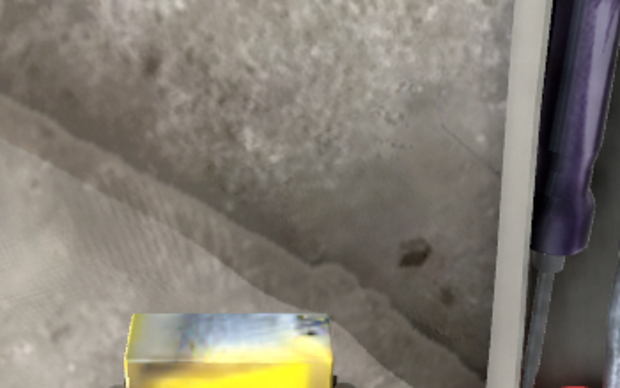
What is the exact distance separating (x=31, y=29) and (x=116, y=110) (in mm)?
30

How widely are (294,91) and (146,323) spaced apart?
4.17 inches

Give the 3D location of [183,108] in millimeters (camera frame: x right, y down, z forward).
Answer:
(-33, -22, 265)

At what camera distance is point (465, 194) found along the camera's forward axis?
0.996 ft

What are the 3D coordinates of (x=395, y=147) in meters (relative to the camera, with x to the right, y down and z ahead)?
(0.024, -0.013, 0.289)

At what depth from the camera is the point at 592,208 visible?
28.9cm

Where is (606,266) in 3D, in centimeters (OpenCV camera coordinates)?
(9.2, 2.3, 32.1)

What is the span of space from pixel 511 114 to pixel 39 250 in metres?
0.133

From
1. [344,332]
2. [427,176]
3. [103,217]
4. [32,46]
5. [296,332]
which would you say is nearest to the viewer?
[296,332]

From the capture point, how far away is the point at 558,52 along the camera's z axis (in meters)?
0.266

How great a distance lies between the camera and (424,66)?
0.279 m

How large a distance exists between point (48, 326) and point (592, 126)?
0.159 metres

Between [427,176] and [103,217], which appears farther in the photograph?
[427,176]

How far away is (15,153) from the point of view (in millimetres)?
259

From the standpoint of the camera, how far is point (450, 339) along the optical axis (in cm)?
33.1

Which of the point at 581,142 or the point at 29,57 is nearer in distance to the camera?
the point at 29,57

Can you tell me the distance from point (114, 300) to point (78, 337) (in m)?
0.016

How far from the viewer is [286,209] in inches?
11.38

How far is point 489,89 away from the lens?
0.945ft

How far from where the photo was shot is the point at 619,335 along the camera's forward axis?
1.040ft

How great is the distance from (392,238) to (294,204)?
0.034 metres

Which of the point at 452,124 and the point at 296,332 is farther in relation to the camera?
the point at 452,124

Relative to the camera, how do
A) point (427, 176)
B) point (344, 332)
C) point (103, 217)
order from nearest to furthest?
point (103, 217)
point (427, 176)
point (344, 332)
